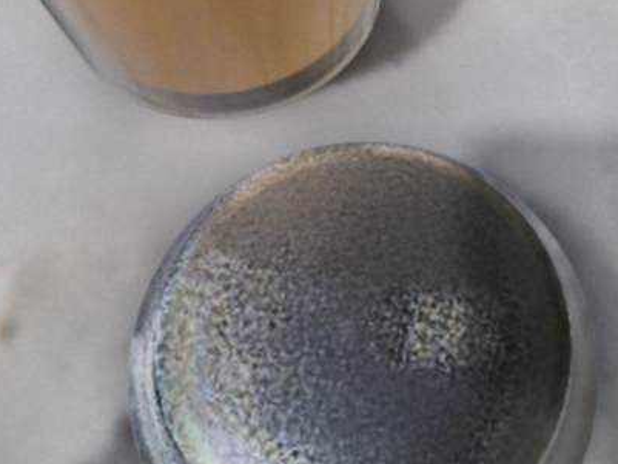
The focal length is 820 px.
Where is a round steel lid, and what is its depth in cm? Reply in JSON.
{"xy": [389, 429], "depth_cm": 10.7}
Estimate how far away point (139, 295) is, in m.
0.130
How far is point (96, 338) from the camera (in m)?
0.127
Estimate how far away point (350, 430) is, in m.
0.107
